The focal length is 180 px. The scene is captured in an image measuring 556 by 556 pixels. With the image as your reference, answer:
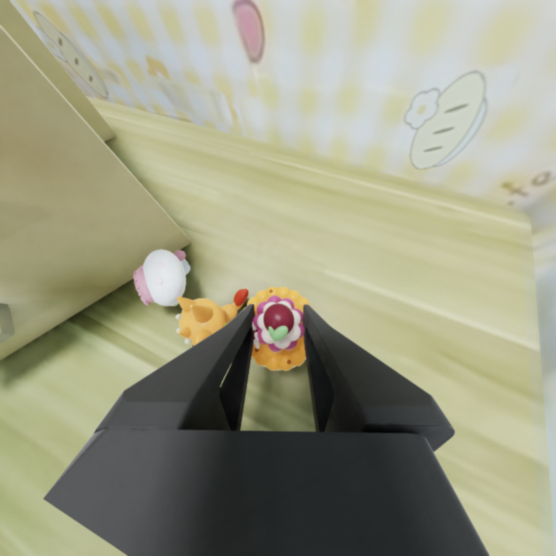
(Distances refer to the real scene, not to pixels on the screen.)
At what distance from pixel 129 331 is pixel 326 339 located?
0.19 meters

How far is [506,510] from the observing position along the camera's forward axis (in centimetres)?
11.7

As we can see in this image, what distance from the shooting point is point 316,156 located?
0.789ft

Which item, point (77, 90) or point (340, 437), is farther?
point (77, 90)

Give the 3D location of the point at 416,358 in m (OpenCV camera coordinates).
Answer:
(0.117, 0.068, 0.150)

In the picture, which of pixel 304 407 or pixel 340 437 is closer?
pixel 340 437

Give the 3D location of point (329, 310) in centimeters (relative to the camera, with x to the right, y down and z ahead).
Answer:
(4.8, 3.0, 16.7)

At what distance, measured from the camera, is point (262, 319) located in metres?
0.10

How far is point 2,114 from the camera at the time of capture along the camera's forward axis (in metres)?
0.08

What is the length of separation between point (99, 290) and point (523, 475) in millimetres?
365

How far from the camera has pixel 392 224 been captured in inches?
7.82

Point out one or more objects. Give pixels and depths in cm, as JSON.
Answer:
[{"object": "white figurine", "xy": [166, 269], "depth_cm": 13.5}]

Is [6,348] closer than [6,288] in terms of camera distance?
No

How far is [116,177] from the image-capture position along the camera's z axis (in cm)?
11.5

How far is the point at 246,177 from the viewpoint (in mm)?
231

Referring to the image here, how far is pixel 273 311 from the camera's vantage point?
87mm

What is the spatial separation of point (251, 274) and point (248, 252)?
0.084 ft

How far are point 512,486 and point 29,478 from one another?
0.34 metres
